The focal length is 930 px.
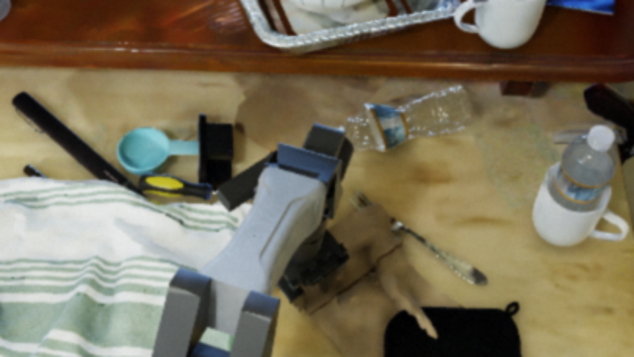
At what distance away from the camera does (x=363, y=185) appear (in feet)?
4.169

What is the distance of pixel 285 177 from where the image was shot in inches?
35.28

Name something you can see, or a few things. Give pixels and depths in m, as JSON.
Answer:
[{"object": "long black bar", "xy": [100, 163], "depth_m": 1.264}, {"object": "white mug", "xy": [517, 10], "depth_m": 1.125}, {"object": "brown paper", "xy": [367, 237], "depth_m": 1.203}, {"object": "black clamp", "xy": [631, 115], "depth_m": 1.258}]

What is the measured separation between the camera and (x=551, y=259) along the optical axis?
121.2 centimetres

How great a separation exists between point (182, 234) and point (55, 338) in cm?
21.0

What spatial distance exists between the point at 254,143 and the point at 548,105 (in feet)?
1.416

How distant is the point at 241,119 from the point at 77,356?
1.360 feet

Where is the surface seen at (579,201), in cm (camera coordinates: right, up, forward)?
(32.0, -2.8, 113.2)

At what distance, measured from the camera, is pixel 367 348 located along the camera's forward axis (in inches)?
44.58

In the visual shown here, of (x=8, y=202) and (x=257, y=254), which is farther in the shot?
(x=8, y=202)

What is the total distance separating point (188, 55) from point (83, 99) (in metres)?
0.232

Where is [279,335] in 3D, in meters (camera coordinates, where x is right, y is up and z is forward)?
(-0.047, -0.195, 1.143)

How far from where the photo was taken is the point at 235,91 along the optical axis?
135.8 centimetres

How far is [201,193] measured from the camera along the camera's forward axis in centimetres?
123.5

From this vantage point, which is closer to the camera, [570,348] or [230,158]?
[570,348]

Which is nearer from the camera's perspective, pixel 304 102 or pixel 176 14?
pixel 176 14

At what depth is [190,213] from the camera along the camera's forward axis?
122.3 cm

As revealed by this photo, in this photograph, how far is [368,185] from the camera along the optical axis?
1271 millimetres
